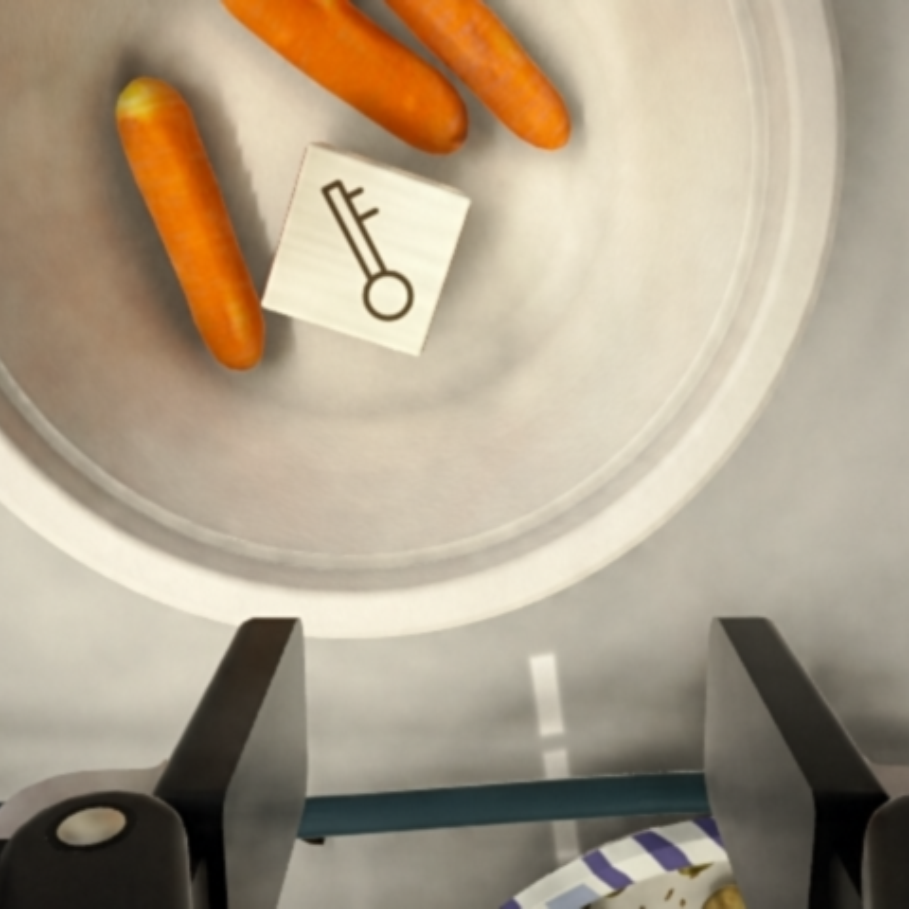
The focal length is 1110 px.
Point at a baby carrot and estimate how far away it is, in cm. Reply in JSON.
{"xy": [438, 124], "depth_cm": 20.9}
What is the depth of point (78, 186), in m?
0.210
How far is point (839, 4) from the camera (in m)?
0.224
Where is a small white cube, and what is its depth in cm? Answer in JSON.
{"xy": [374, 222], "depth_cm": 19.6}
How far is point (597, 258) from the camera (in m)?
0.226
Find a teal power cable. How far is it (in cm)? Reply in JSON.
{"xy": [658, 788], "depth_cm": 23.2}
